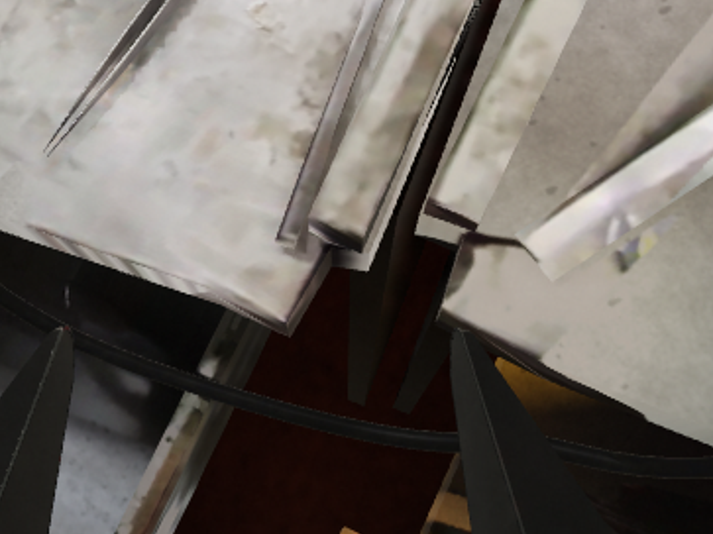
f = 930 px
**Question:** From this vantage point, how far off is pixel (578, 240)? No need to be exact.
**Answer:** 35cm

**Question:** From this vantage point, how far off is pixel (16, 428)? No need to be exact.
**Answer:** 8cm

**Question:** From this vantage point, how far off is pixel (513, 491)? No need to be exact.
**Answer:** 8cm

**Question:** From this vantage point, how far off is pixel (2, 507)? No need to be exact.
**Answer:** 7cm

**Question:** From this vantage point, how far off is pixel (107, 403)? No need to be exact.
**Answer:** 55cm

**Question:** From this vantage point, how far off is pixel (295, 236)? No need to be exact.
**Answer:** 34cm

